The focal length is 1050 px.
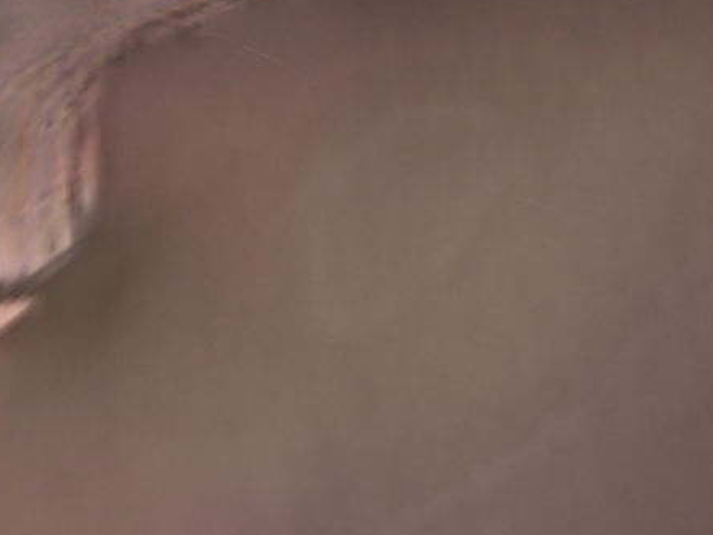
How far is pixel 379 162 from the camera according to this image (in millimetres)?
184

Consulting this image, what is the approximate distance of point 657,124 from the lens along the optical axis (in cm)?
18.8

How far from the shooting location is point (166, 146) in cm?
18.1

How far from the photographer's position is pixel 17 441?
17.5 cm

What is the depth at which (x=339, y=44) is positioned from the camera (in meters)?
0.186

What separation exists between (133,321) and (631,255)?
0.087 m

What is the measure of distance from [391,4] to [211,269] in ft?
0.191

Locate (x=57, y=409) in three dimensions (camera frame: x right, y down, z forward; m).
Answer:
(-0.050, 0.024, 0.176)

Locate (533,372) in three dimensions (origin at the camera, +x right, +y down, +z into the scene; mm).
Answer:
(30, 18, 180)

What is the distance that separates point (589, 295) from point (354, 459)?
1.96 inches

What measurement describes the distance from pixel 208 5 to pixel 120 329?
6.1 cm

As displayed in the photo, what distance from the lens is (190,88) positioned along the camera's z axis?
0.184 meters

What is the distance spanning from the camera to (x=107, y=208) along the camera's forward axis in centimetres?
18.0

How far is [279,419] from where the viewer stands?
176 mm

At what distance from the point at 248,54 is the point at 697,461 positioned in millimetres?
105

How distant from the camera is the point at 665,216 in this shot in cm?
18.5

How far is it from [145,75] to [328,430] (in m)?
0.070

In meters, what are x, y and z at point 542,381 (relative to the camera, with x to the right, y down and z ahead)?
(0.032, 0.020, 0.179)
